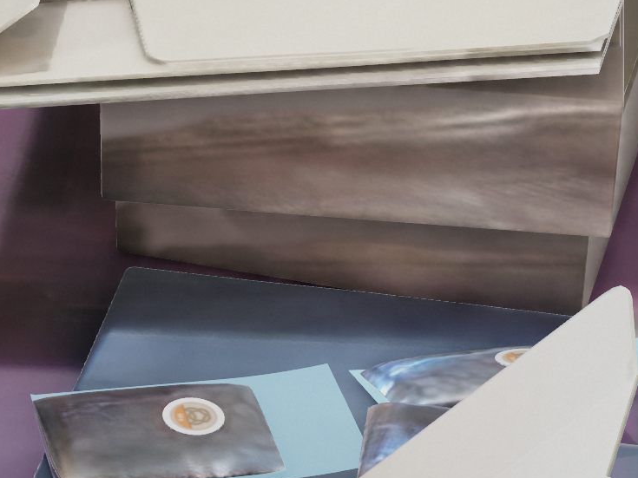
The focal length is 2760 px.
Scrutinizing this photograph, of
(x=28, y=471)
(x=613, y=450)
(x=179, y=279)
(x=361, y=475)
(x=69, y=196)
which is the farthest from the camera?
(x=69, y=196)

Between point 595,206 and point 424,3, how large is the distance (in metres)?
0.15

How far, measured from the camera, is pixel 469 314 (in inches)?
65.31

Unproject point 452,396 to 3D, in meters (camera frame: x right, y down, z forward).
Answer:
(0.074, 0.087, 1.538)

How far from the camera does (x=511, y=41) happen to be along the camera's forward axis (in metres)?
1.52

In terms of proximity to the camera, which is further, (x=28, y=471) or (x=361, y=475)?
(x=28, y=471)

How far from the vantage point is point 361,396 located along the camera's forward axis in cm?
158.5

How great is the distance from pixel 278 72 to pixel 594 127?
0.607ft

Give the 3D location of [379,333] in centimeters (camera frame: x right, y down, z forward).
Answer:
(3.6, 5.6, 163.9)

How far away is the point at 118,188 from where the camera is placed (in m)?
1.62

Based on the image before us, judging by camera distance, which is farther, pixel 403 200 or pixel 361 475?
pixel 403 200

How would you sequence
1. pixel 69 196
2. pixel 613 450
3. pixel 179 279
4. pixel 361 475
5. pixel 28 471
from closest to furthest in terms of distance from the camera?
pixel 613 450
pixel 361 475
pixel 28 471
pixel 179 279
pixel 69 196

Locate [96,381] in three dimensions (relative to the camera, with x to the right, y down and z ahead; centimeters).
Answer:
(-12.8, 8.2, 159.1)

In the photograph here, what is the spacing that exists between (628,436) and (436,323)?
13.4 cm

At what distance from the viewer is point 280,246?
172.5 centimetres

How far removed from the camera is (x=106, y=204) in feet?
5.94

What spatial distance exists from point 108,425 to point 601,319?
12.62 inches

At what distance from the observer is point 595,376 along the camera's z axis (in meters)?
1.28

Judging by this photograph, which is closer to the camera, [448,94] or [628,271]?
[448,94]

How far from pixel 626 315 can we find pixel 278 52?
31.7cm

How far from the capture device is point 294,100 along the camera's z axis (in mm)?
1581

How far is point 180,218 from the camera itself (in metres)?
1.73

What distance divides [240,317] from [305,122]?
13.6 cm
